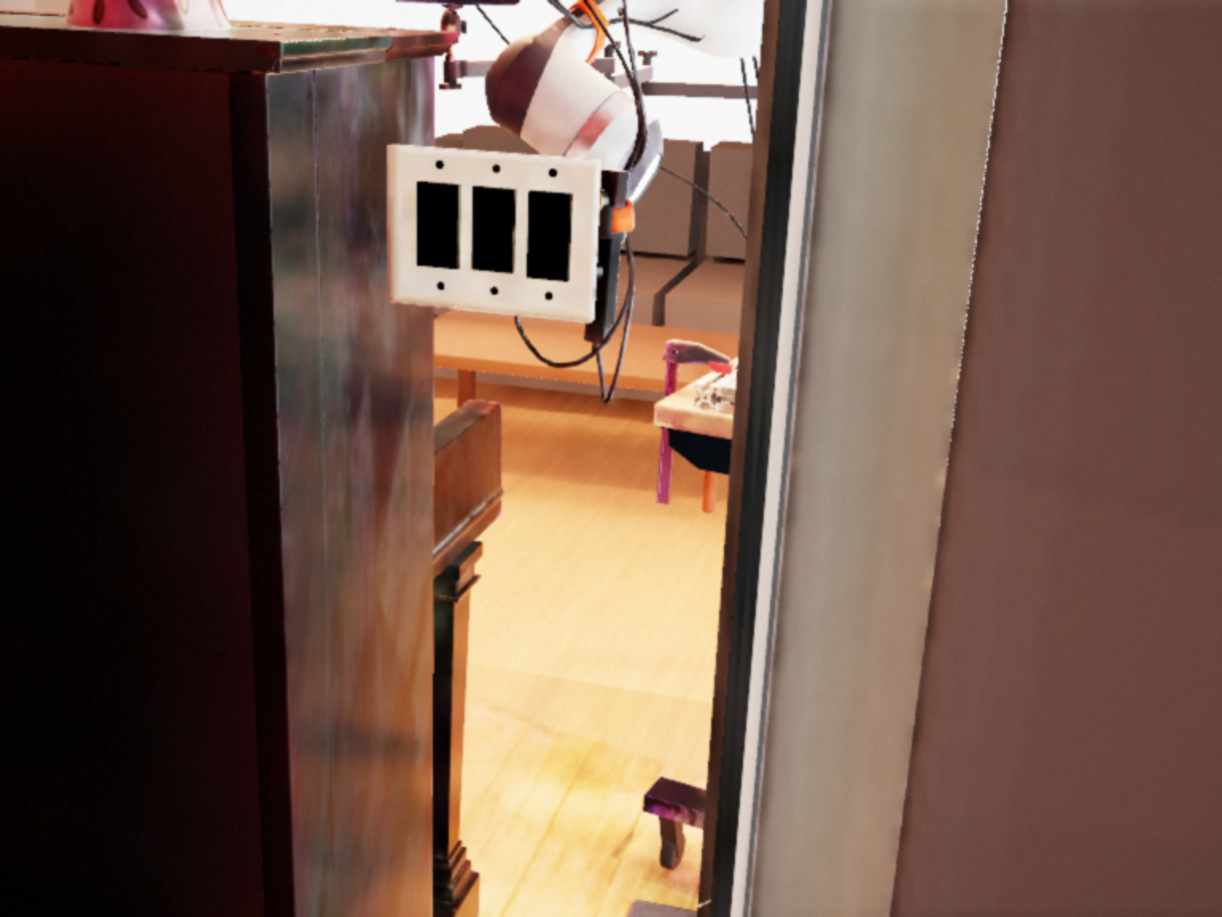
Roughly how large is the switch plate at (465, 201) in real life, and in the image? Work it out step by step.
Physical size ~ 17.3 cm
Opposite edges: (386, 225), (598, 241)
Size in pixels = sqrt((598 - 386)**2 + (241 - 225)**2) = 213 px
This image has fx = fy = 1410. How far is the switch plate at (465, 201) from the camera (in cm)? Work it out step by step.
Distance = focal length * physical size / size in pixels = 1410 * 17.3 / 213 = 114.5 cm
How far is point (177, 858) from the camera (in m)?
1.434
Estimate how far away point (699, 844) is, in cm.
234.4
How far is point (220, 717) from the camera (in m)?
1.364
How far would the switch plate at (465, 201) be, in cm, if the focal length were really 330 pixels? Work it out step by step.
Distance = focal length * physical size / size in pixels = 330 * 17.3 / 213 = 26.8 cm
